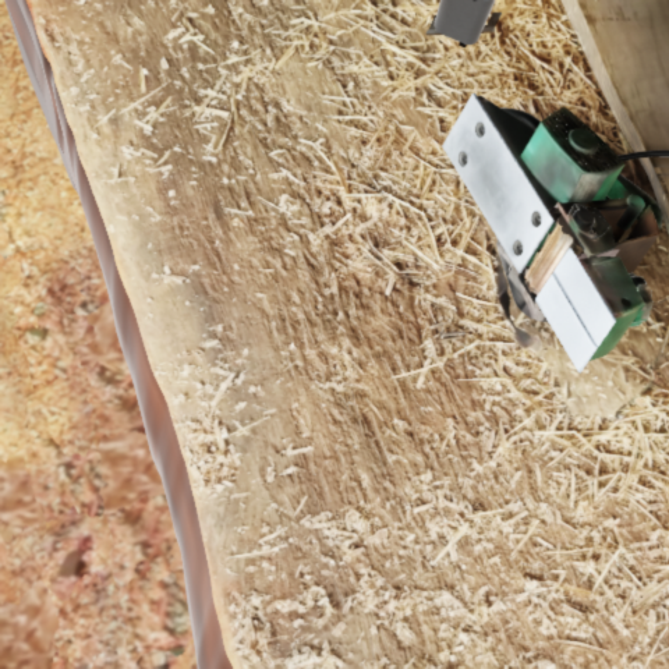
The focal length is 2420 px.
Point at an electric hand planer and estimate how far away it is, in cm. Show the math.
Location: (576, 290)
Endpoints: (465, 104), (642, 323)
Size in the image = √((642 − 465)² + (323 − 104)²) = 282 px
Actual size ≈ 28.7 cm
Distance = focal length × actual size ÷ size in the image = 2420 × 28.7 ÷ 282 = 246.3 cm
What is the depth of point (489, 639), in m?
2.24
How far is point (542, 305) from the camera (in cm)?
236.0
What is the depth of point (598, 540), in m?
2.29
